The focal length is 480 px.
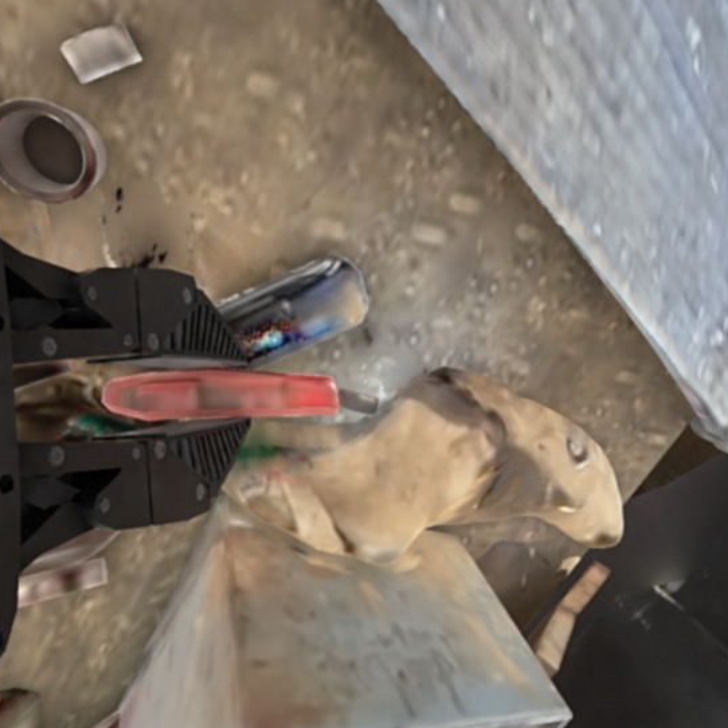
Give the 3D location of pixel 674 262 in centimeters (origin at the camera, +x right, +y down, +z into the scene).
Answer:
(18.9, -5.9, 28.4)

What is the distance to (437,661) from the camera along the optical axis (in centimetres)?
26.6

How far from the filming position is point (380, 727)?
216mm

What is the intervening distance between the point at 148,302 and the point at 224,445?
0.064 meters

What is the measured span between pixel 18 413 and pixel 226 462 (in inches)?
4.75

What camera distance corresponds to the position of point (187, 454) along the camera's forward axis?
6.17 inches

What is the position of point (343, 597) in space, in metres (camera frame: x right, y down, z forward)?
(-0.012, 0.140, 0.279)

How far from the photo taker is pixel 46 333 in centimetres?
10.2

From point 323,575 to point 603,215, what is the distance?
260 mm

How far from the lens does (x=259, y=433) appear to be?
297 millimetres

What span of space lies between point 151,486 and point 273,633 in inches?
5.68

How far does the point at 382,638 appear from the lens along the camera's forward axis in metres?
0.264

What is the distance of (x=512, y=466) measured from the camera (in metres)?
0.349

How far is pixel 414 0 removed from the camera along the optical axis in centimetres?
18.9
